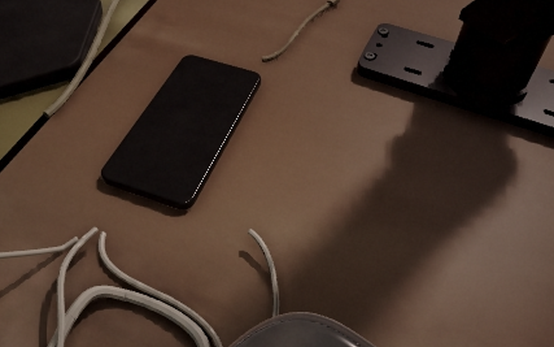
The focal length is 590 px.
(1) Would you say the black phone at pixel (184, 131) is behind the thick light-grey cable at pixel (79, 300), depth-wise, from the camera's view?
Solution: yes
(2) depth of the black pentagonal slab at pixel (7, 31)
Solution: Maybe 49.5 centimetres.
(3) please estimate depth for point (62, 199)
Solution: The depth is 40.3 centimetres.
